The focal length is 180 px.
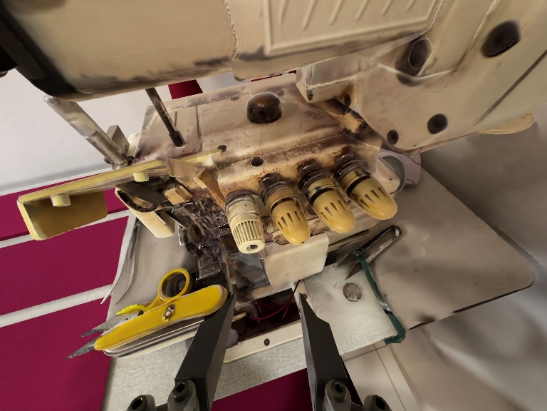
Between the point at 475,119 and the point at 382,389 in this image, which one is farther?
the point at 382,389

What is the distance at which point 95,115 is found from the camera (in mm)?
375

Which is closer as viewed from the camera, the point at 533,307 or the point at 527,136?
the point at 527,136

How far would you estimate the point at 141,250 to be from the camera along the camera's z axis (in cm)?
18.7

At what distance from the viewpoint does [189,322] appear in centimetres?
14.6

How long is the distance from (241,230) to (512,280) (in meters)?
0.347

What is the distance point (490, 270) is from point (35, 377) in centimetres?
55.7

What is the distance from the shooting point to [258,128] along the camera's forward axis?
0.124 metres

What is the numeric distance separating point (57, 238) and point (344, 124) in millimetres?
469

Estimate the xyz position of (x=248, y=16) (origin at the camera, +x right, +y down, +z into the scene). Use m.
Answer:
(-0.005, -0.039, 0.036)

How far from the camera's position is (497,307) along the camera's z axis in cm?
31.8

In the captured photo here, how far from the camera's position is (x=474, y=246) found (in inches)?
9.71

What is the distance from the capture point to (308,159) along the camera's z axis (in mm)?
113

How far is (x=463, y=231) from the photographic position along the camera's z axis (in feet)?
0.854

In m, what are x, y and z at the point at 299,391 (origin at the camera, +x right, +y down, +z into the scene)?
(0.042, 0.299, 0.284)

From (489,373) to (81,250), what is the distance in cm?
80.3

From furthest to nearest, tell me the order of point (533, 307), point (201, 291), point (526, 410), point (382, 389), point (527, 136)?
point (382, 389), point (526, 410), point (533, 307), point (527, 136), point (201, 291)
